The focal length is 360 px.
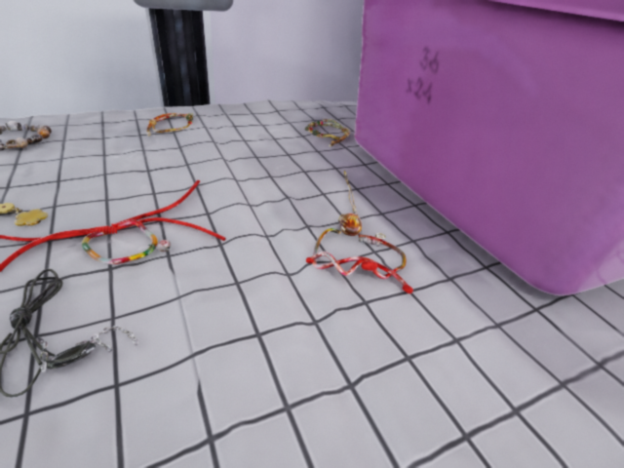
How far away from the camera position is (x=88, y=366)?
7.54 inches

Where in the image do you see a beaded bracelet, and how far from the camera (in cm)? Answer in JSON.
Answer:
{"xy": [13, 127], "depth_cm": 39.9}

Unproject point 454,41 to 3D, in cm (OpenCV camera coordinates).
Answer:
(10.6, -14.2, 26.5)

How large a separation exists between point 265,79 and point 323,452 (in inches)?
57.68

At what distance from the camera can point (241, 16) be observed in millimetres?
1555

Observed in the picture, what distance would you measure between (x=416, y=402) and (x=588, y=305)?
0.17 meters

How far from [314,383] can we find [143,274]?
140 millimetres

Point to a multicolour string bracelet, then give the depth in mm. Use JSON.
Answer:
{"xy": [161, 245], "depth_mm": 266}

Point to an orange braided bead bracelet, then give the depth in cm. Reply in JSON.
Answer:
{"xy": [189, 116], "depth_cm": 46.9}

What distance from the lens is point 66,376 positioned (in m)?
0.18

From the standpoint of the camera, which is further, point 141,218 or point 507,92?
point 141,218

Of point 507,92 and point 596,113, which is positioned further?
point 507,92

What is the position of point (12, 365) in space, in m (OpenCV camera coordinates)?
(-0.157, 0.068, 0.187)

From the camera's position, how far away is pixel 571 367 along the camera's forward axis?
219mm

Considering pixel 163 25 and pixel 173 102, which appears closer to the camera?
pixel 163 25

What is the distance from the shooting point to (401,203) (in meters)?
0.35

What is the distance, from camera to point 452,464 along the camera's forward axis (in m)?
0.16

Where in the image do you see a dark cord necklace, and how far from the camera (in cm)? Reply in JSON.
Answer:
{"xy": [24, 317], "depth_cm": 20.3}

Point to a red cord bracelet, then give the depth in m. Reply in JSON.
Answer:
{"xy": [348, 220], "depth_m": 0.301}

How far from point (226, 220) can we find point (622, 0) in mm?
270

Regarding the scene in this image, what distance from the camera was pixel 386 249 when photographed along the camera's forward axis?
0.966 feet

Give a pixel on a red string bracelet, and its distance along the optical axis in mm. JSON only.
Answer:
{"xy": [67, 234], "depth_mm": 267}

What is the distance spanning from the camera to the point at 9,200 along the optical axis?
0.30 m
